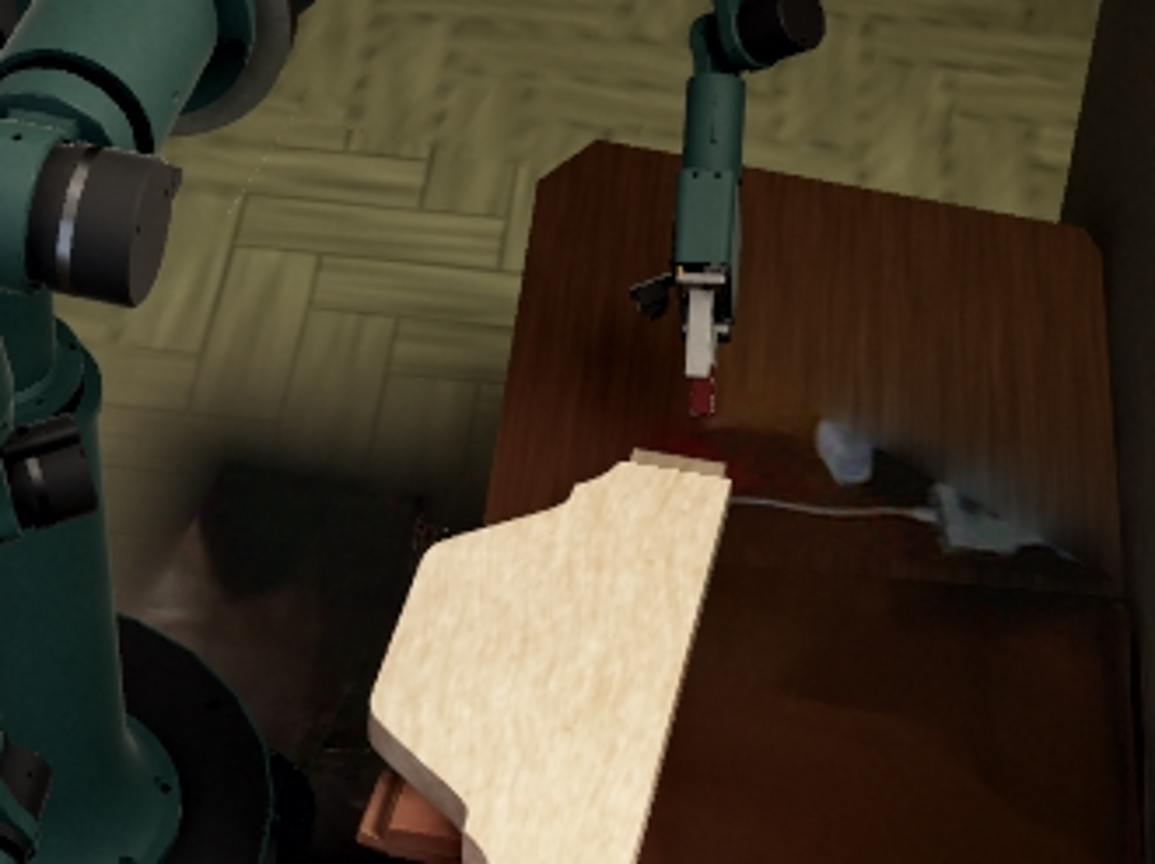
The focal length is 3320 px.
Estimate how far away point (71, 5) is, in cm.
165.9
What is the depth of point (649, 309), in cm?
254.2
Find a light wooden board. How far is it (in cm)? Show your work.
Location: (572, 676)
Endpoints: (394, 633), (677, 706)
Size in pixels = √((677 − 394)² + (706 − 633)²) = 292 px
Physical size ≈ 21.3 cm
Distance = focal length × physical size ÷ size in pixels = 3320 × 21.3 ÷ 292 = 242.2 cm
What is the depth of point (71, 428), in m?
1.87
